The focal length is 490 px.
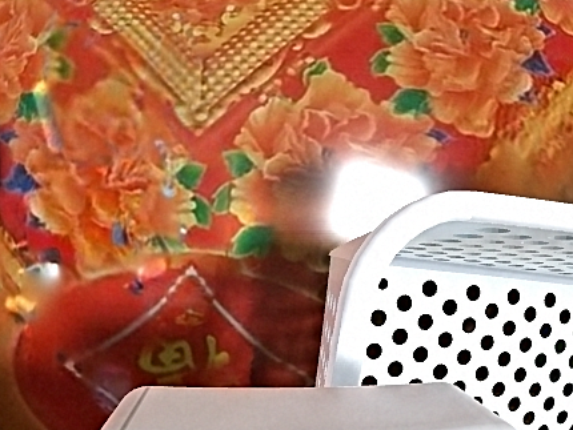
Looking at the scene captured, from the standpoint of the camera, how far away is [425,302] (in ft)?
0.712

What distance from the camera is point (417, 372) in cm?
21.6

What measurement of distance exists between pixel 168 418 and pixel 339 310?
0.055 meters

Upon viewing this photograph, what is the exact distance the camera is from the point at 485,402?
217 mm

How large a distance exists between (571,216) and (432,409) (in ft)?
0.238

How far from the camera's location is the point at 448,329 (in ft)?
0.714

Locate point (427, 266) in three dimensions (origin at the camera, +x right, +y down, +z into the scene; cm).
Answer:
(6.4, 2.3, 21.8)

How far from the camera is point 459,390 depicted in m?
0.067

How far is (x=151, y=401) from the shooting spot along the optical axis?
0.061m

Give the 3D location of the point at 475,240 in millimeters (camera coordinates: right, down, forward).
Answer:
(56, 7, 140)

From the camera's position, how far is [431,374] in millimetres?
216

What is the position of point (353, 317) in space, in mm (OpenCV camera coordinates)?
(14, 21, 100)

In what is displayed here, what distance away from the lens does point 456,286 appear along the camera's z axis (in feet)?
0.718

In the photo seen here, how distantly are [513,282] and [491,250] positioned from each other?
6.8 centimetres

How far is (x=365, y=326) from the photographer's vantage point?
10.1cm
